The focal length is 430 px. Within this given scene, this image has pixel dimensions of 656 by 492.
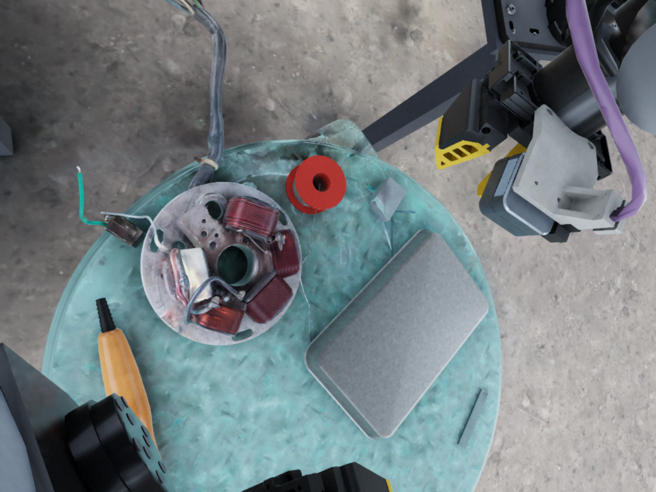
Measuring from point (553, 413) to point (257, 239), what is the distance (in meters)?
1.101

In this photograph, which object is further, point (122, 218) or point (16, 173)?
point (16, 173)

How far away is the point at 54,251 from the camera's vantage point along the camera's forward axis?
0.700m

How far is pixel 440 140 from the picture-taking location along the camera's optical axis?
334mm

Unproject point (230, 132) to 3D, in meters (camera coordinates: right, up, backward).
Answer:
(-0.188, 0.219, -0.836)

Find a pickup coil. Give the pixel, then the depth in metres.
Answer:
[118, 227], 0.297 metres

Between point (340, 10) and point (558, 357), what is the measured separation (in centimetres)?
101.6

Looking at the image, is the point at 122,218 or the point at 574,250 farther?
the point at 574,250

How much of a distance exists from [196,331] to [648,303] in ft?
4.804

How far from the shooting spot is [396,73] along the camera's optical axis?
1013mm

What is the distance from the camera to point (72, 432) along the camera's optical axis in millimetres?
114

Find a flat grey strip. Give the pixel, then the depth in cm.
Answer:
[470,428], 43.3 cm

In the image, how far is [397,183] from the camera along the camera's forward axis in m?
0.410

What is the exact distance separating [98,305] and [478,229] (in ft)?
3.091

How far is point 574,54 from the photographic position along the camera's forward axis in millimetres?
269

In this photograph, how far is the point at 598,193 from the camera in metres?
0.252

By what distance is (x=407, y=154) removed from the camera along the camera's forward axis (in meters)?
1.008

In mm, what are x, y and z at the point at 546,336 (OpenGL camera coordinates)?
(567, -234, -1129)

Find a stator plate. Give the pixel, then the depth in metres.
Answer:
(213, 307), 0.298 metres

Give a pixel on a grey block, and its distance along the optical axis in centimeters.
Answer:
(385, 191), 40.3 centimeters

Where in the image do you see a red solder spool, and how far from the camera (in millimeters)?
(328, 178), 368 millimeters

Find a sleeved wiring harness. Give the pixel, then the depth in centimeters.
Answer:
[218, 37], 36.0 centimeters

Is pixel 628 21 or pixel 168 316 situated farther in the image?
pixel 168 316
